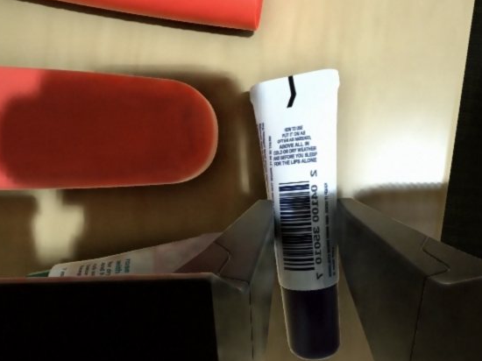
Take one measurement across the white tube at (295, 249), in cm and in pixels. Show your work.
Actual size ~ 8.2 cm
Edges: (294, 75), (296, 355)
Size in the image = sqrt((296 - 294)**2 + (355 - 75)**2) = 280 px
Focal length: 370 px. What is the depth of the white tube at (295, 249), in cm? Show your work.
Distance from the camera = focal length * actual size / size in the image = 370 * 8.2 / 280 = 10.8 cm
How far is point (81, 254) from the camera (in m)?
0.139
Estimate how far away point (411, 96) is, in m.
0.133
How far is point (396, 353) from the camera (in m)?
0.072
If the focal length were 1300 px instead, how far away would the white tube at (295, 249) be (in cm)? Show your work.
Distance from the camera = focal length * actual size / size in the image = 1300 * 8.2 / 280 = 38.1 cm
